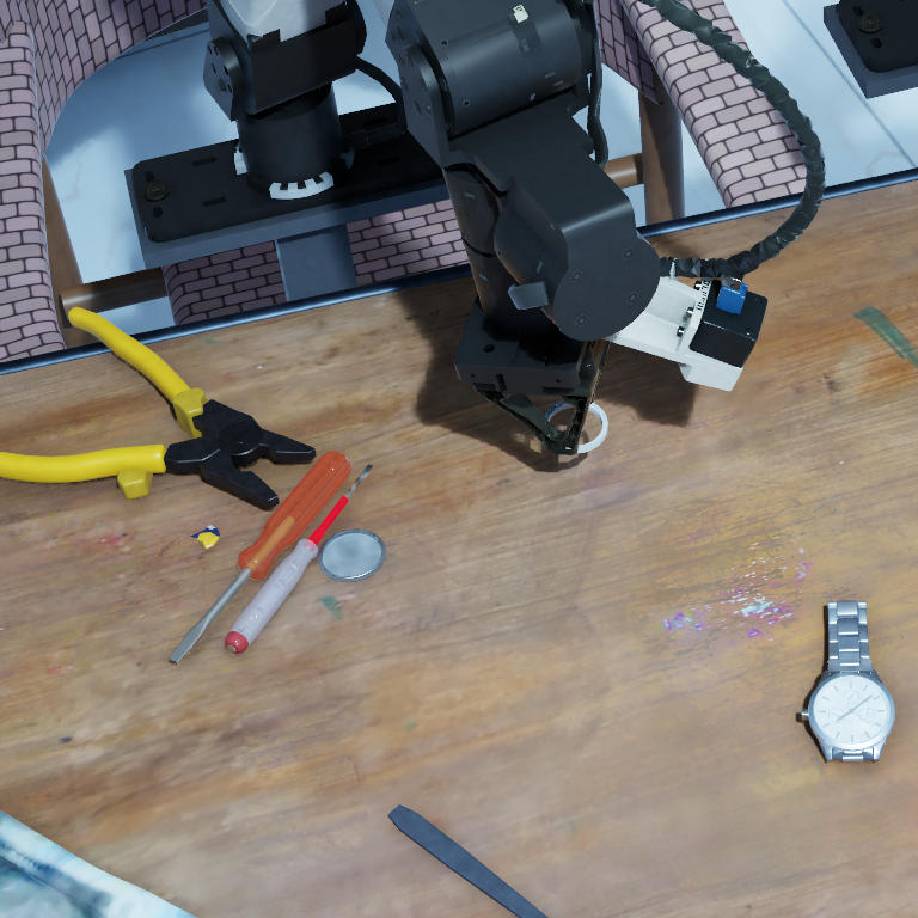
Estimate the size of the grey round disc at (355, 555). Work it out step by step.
Real size ~ 3.7 cm
Opposite edges: (317, 555), (386, 555)
Apparent size = 386 - 317 = 69 px
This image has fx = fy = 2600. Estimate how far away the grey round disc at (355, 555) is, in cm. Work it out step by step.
Distance from the camera = focal length * real size / apparent size = 2600 * 3.7 / 69 = 139.4 cm
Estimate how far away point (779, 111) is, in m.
1.148
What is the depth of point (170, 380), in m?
1.493
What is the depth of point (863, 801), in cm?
126.9
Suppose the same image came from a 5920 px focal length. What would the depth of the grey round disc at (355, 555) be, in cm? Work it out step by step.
Distance from the camera = focal length * real size / apparent size = 5920 * 3.7 / 69 = 317.4 cm
